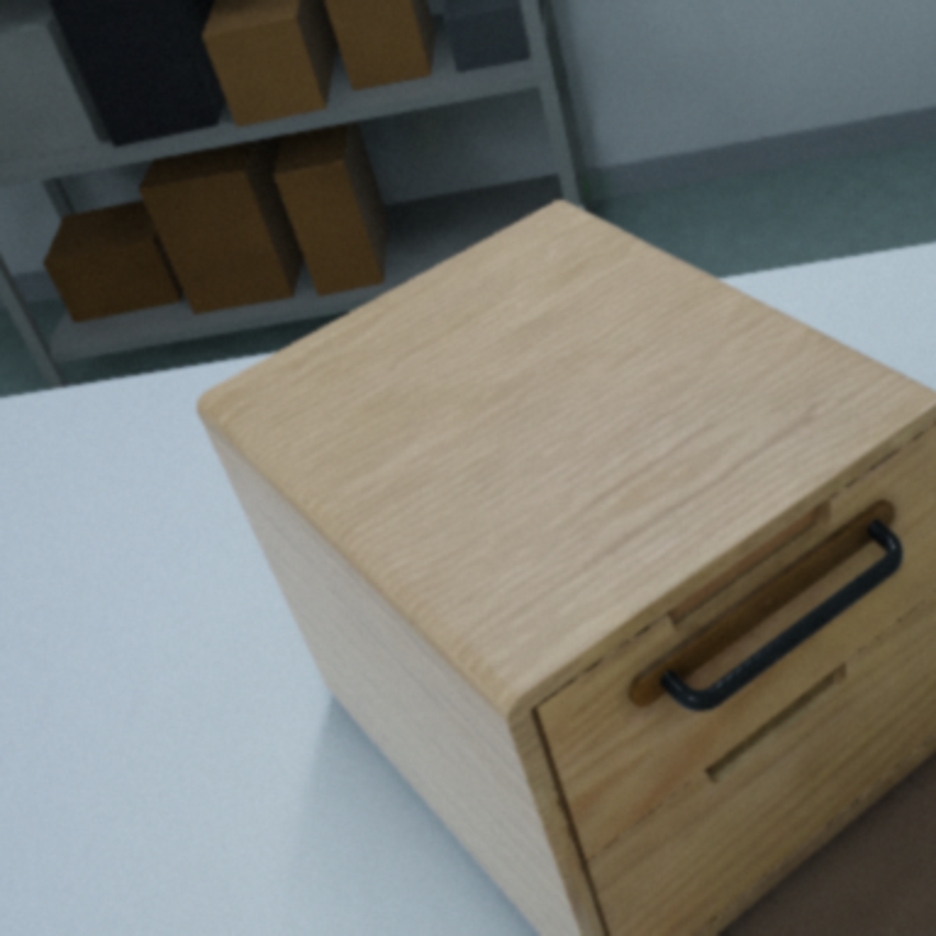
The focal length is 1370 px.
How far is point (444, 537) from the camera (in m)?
0.816
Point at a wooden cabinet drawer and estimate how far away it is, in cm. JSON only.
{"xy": [617, 678], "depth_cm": 75.4}
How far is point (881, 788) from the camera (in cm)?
100.2
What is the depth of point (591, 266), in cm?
101.6
